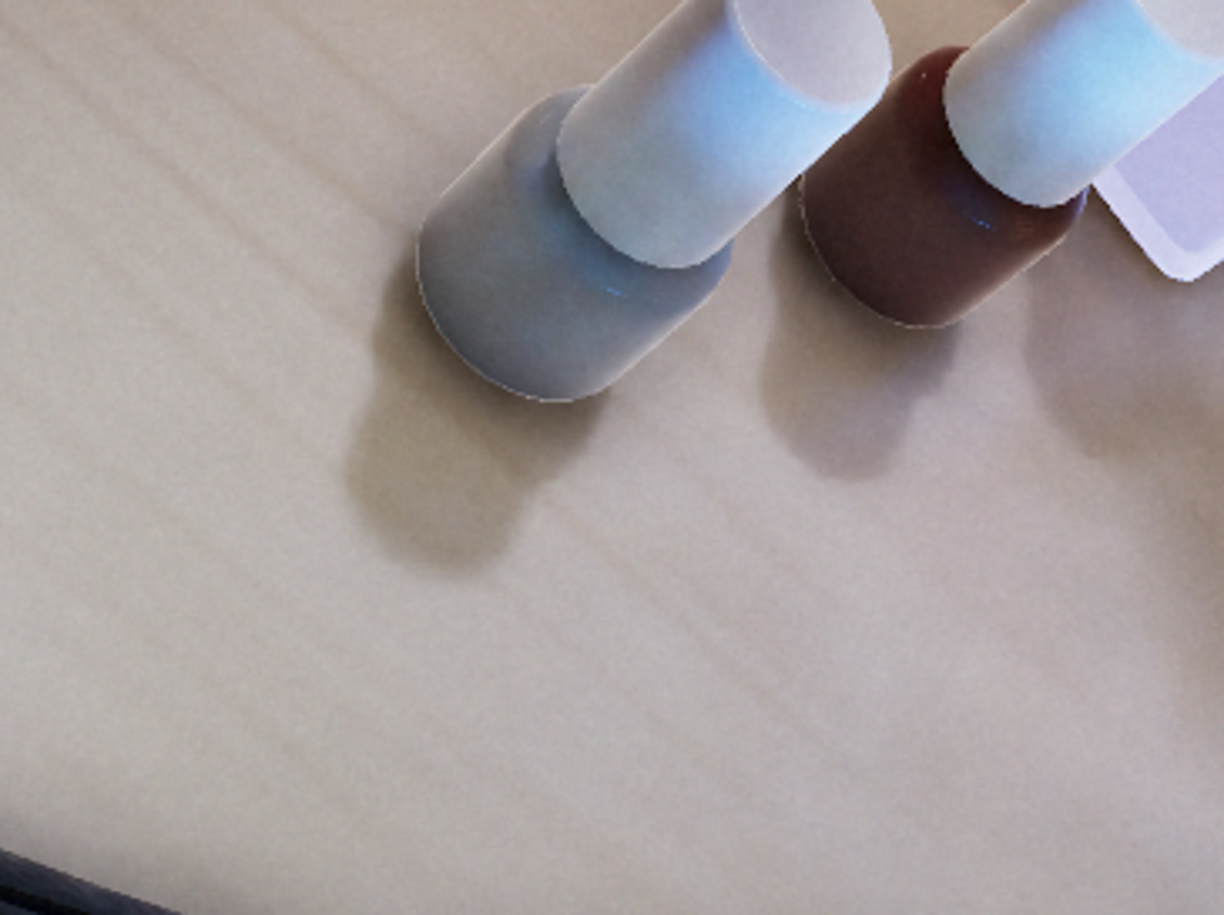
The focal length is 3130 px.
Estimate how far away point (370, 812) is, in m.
0.224
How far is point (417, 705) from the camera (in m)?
0.230
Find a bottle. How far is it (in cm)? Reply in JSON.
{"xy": [565, 276], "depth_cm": 23.3}
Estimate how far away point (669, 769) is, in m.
0.241
